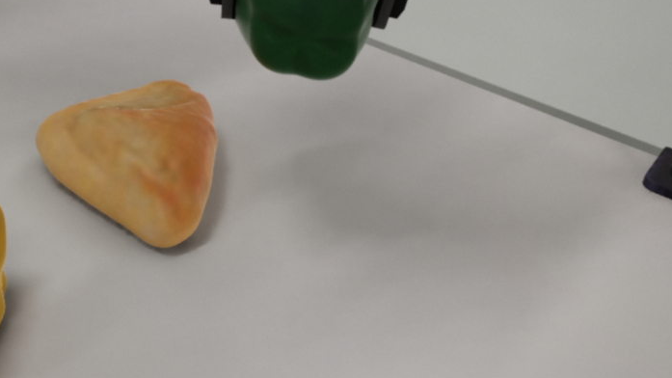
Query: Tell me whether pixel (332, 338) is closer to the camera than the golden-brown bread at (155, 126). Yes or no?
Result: yes
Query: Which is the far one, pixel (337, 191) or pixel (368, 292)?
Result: pixel (337, 191)
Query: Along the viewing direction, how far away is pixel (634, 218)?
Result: 49 centimeters
